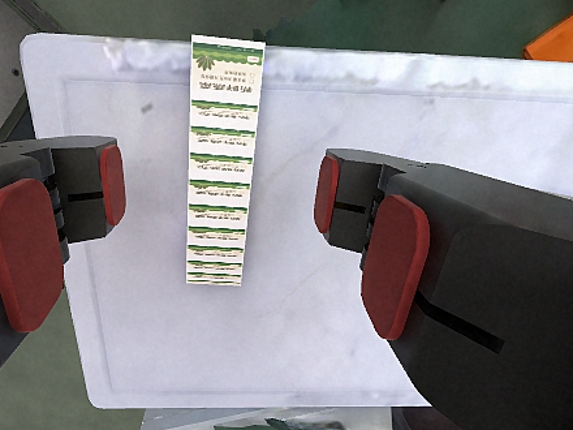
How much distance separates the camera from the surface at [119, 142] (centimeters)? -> 24.1 centimeters
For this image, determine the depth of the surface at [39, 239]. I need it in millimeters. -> 66 millimeters
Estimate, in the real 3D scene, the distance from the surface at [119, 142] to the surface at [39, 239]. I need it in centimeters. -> 20.3 centimeters
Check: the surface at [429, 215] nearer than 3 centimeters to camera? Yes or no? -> no
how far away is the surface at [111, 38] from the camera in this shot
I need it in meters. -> 0.219 meters
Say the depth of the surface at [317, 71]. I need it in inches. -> 10.0 inches
